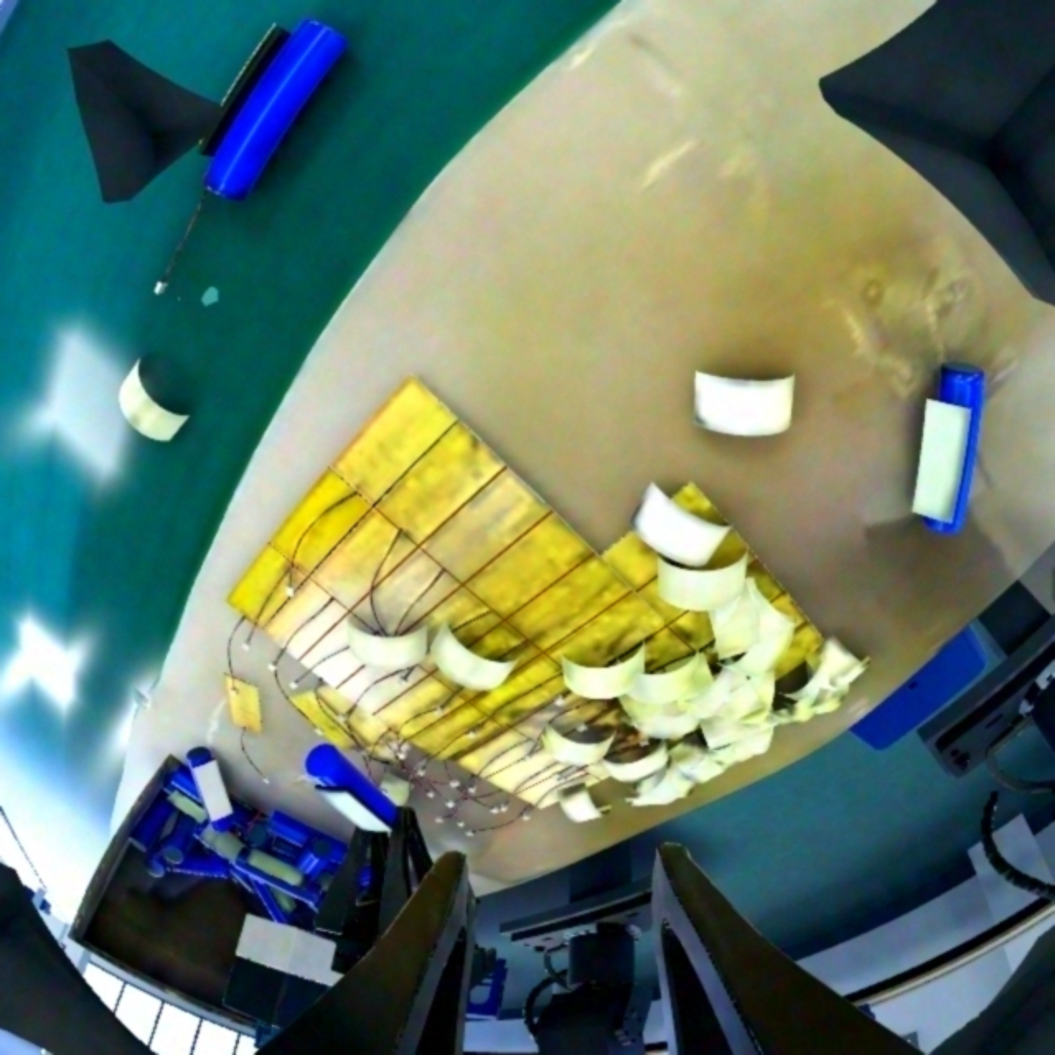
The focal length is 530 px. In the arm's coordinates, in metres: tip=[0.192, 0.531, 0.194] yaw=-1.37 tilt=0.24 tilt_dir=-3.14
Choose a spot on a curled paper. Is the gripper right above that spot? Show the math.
Curled paper: pixel (370, 647)
Going straight down, the gripper lands at: (563, 533)
Error right in the picture ≈ -0.080 m
Error up in the picture ≈ -0.046 m
Picture right, in the arm's axes = (cos(yaw), sin(yaw)) = (cos(-1.37), sin(-1.37)) = (0.199, -0.980)
Picture up, in the arm's axes = (-sin(yaw), cos(yaw)) = (0.980, 0.199)
Move = error right × picture right + error up × picture up = -0.080 × (0.199, -0.980) + (-0.046) × (0.980, 0.199) = (-0.061, 0.069) m
Goal = tip + move = (0.192, 0.531) + (-0.061, 0.069) = (0.131, 0.600) m
Length of the move = √((-0.061)² + 0.069²) = 0.092 m
Lined up (within 0.02 m)? 0.092 ≥ 0.02, so no
